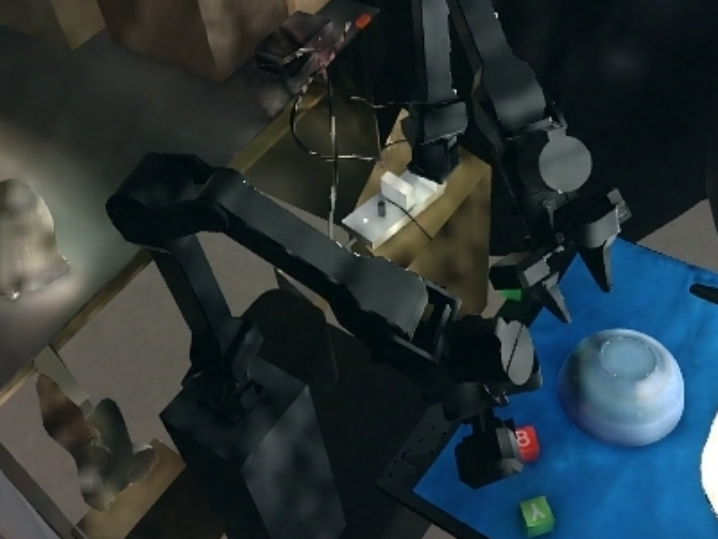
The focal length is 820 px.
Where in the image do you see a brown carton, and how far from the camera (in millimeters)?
[231, 2], 1458 millimeters

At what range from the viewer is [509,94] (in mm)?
898

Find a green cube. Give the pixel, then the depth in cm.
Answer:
(534, 518), 88.6 cm

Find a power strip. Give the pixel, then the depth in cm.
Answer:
[367, 224], 158.3 cm

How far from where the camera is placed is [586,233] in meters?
0.88

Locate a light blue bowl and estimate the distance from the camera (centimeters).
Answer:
(613,375), 93.9 centimeters

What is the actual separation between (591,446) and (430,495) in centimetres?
19.8

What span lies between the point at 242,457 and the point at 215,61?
0.79 meters

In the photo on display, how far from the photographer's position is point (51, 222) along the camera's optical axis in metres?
1.18

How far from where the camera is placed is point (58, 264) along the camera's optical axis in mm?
1226

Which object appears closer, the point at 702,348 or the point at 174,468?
the point at 702,348

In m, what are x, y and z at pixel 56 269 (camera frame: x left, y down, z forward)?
(0.458, 0.000, 1.223)

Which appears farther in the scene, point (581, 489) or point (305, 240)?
point (581, 489)

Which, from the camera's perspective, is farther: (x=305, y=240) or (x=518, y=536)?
(x=518, y=536)

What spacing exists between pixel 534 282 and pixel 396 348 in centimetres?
23.3

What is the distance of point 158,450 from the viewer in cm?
151.5

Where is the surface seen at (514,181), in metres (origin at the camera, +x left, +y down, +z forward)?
(-0.175, -0.099, 0.923)

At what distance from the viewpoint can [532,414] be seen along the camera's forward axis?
99.9 cm

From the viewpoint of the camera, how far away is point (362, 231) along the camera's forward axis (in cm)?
157.3

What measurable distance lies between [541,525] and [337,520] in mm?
544

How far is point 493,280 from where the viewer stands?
0.93 metres
